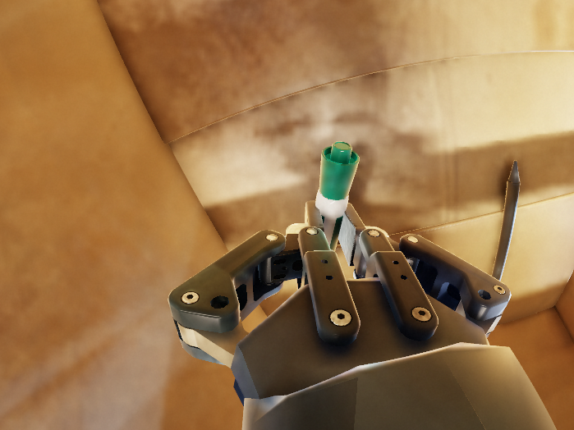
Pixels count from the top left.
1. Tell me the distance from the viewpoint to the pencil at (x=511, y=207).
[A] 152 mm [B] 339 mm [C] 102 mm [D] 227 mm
A
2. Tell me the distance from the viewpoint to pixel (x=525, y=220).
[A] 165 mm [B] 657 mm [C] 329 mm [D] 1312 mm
A
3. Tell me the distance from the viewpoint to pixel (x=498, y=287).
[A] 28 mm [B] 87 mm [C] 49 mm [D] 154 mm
B
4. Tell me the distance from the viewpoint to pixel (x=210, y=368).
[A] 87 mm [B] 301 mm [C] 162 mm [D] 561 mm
C
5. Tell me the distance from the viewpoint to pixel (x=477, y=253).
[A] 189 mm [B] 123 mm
A
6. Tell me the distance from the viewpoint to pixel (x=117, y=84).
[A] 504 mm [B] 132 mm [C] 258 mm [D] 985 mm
B
